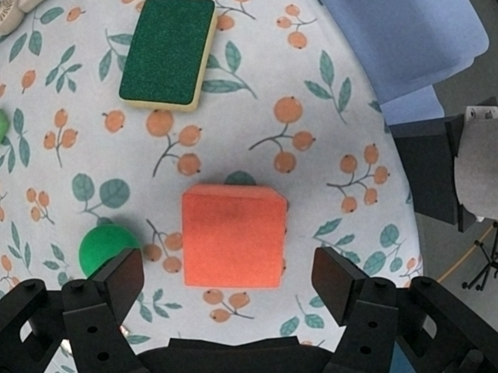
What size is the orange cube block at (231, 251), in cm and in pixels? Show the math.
Physical span ≈ 8.2 cm
Endpoints: (230, 288), (234, 185)
Span in the image = √((234 − 230)² + (288 − 185)²) = 103 px
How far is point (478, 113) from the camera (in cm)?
19.0
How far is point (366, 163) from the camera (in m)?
0.22
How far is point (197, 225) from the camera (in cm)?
15.5
